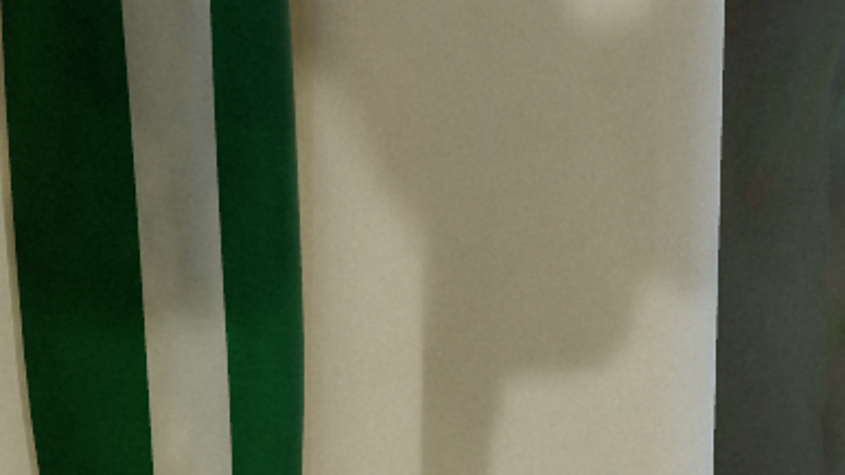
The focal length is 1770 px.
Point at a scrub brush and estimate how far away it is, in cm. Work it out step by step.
Pixel: (202, 176)
Endpoints: (17, 383), (304, 367)
Span in pixels = sqrt((304 - 17)^2 + (383 - 367)^2) = 287 px
Real span: about 2.3 cm
Distance from the camera = focal length * real span / span in pixels = 1770 * 2.3 / 287 = 14.2 cm
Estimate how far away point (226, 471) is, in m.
0.14
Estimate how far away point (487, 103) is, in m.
0.17
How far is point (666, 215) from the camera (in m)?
0.17
